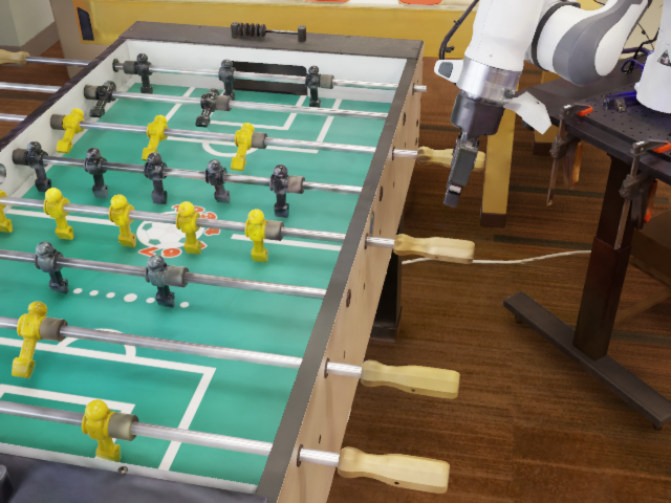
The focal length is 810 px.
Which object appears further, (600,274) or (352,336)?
(600,274)

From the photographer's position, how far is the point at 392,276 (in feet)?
7.175

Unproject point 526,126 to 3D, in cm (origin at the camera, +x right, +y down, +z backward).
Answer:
(27.9, -18.3, -117.8)

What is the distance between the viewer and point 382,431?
205.6 cm

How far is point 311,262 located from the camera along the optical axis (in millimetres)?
1387

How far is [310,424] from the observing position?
1.003 m

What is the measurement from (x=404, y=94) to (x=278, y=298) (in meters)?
0.593

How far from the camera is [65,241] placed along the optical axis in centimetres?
144.6

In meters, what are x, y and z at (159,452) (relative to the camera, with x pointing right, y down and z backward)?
(-0.229, 0.262, -1.052)

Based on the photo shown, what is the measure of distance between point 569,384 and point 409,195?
1042 millimetres

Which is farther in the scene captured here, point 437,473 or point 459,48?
point 459,48

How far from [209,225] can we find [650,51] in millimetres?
1164

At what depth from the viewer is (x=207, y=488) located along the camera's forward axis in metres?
0.866

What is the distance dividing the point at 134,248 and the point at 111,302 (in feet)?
0.489

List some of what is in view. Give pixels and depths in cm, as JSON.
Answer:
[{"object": "foosball rod", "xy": [259, 138], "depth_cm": 157.3}, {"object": "yellow midfield rod", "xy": [187, 219], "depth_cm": 133.8}, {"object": "yellow goalie rod", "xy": [118, 423], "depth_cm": 97.3}]

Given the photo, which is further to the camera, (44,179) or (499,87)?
(44,179)

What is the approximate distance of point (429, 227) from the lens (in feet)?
9.200

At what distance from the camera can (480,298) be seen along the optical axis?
248.7 centimetres
